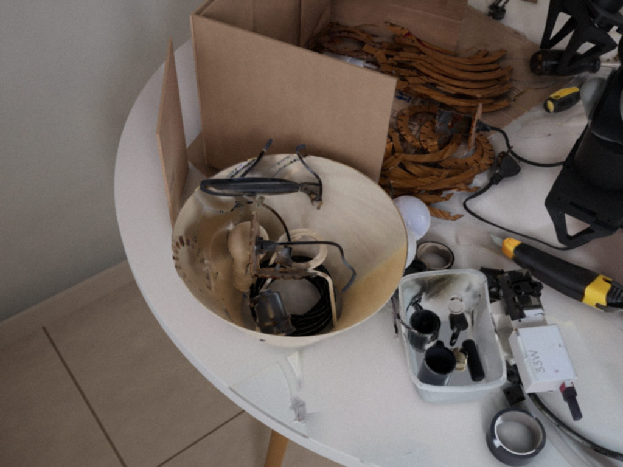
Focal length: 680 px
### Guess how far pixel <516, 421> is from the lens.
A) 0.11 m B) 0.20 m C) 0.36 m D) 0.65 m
D

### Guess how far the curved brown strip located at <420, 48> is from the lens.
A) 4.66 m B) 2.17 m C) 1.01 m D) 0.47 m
C

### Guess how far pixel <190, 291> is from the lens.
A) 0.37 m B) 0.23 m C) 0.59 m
C

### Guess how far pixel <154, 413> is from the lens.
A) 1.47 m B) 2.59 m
A

